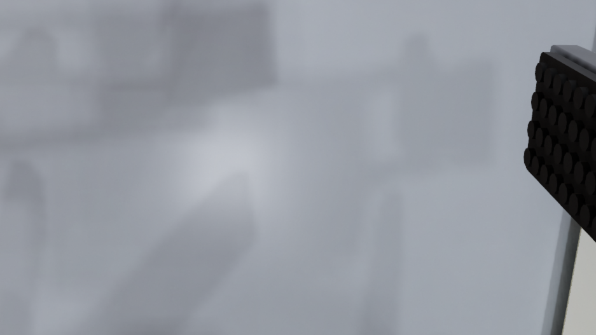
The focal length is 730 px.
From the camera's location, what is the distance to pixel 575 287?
239mm

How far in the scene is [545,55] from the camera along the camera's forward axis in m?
0.116

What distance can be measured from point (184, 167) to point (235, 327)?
0.161 ft

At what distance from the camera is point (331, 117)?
213 mm

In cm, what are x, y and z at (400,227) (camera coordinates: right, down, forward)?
(3.2, 1.9, 22.5)

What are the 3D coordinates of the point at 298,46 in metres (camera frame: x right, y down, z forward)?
(0.000, -0.034, 0.207)

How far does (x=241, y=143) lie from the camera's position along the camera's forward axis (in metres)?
0.205

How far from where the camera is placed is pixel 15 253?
0.189 m

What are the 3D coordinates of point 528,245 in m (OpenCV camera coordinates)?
(0.076, 0.026, 0.241)

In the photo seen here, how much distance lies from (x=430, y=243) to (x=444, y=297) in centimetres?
1.9

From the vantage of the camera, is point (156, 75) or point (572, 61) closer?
point (572, 61)

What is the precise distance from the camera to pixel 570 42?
237 mm

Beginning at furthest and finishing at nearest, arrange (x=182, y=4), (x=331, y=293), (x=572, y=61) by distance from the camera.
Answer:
1. (x=331, y=293)
2. (x=182, y=4)
3. (x=572, y=61)

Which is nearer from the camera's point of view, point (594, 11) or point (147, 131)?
point (147, 131)

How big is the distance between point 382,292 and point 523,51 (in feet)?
0.290

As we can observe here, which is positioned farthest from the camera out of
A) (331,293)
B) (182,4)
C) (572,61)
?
(331,293)

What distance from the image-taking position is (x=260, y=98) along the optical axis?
20.5 centimetres

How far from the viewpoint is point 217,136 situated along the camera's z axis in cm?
20.3

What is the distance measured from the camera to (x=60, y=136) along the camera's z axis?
0.189 m

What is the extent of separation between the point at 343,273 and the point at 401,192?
0.030 metres

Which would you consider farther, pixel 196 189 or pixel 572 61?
pixel 196 189

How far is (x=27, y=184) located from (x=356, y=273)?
0.098 meters
